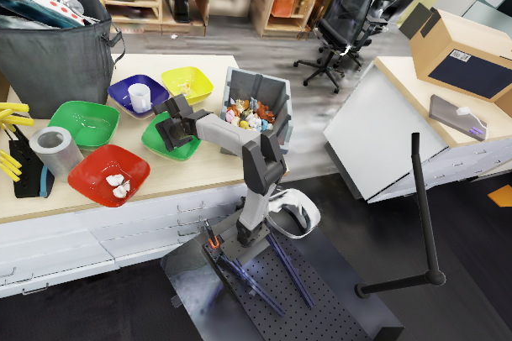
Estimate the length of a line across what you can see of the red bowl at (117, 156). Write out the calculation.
Physical span ≈ 19.6 cm
Edge pixels: (91, 200), (125, 149)
Apparent span = √((125 − 91)² + (200 − 149)²) = 61 px
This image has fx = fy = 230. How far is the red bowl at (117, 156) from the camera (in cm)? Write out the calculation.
Distance = focal length × physical span ÷ apparent span = 230 × 19.6 ÷ 61 = 73.9 cm
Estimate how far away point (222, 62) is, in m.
1.272
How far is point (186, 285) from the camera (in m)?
0.772
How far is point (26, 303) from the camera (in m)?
1.278
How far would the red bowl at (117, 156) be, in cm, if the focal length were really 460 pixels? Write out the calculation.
Distance = focal length × physical span ÷ apparent span = 460 × 19.6 ÷ 61 = 147.8 cm
